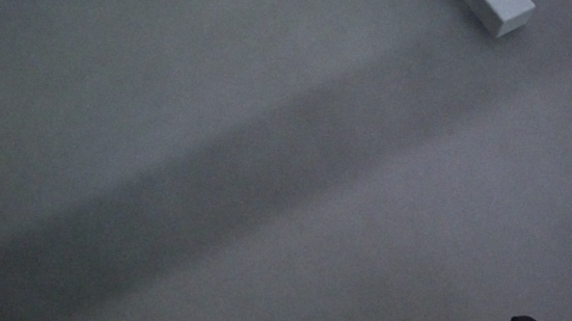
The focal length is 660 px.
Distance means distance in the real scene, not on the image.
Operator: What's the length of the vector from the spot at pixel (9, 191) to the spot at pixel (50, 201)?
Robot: 49 millimetres.
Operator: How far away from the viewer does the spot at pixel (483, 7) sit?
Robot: 810 millimetres.
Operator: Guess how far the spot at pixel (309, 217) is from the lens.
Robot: 723 millimetres.
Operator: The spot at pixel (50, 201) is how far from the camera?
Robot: 724 millimetres.
